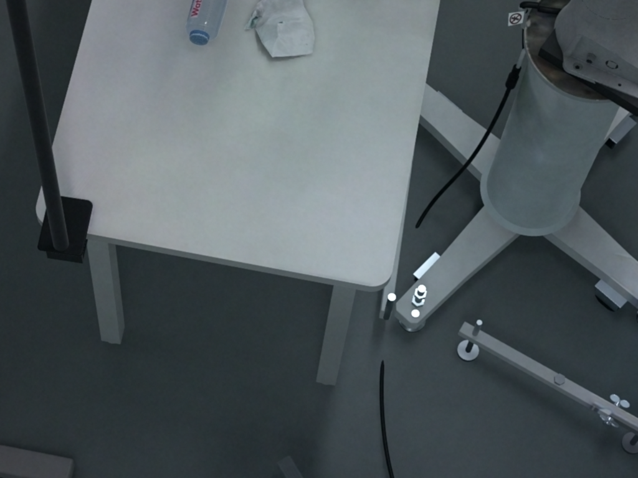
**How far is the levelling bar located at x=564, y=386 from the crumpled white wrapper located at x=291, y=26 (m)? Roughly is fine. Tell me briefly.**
Somewhere around 1.0 meters.

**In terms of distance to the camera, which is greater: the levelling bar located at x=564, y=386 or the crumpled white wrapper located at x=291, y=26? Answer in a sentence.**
The levelling bar is the farther one.

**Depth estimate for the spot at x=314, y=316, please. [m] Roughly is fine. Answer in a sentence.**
The spot at x=314, y=316 sits about 3.6 meters away.

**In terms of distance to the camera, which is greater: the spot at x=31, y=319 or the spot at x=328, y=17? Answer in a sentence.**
That's the spot at x=31, y=319.

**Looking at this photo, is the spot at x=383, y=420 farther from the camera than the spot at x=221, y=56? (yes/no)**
Yes.

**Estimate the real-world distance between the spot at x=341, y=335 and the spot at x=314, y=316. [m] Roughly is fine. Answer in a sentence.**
That's roughly 0.3 meters.

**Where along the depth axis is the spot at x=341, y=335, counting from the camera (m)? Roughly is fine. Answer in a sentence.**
I'd estimate 3.3 meters.

